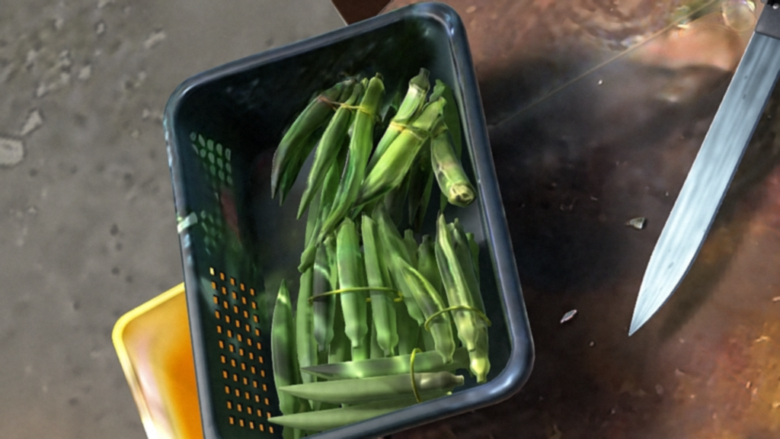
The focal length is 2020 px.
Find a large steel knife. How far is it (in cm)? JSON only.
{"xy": [657, 286], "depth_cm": 153.7}
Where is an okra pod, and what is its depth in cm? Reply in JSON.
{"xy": [450, 170], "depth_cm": 158.6}
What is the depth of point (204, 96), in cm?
167.6
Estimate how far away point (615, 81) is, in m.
1.646
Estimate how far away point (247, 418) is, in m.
1.575
